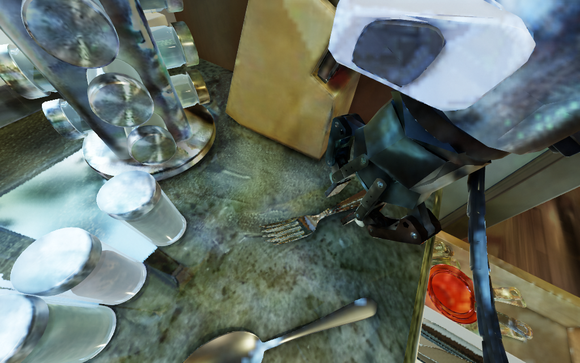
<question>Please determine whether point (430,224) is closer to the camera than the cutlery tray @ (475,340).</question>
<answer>Yep.</answer>
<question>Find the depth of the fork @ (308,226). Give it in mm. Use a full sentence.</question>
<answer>In camera coordinates, the fork @ (308,226) has a depth of 254 millimetres.</answer>
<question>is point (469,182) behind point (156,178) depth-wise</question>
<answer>Nope.</answer>
